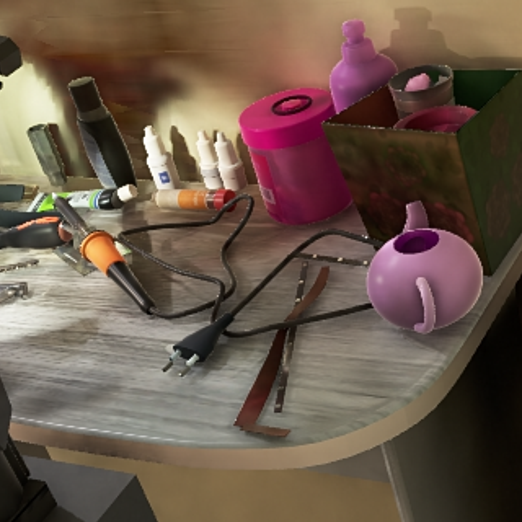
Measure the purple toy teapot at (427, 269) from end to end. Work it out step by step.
Actual size ≈ 8.4 cm
Endpoints: (384, 319), (457, 236)
Size in the image = sqrt((457 - 384)^2 + (319 - 236)^2) = 111 px
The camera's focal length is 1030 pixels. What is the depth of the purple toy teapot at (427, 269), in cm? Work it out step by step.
Distance from the camera = focal length * actual size / size in the image = 1030 * 8.4 / 111 = 77.9 cm
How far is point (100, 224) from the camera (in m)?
1.060
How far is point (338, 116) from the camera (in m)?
0.844
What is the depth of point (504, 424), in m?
0.999
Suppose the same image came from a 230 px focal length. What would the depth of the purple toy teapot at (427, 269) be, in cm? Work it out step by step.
Distance from the camera = focal length * actual size / size in the image = 230 * 8.4 / 111 = 17.4 cm
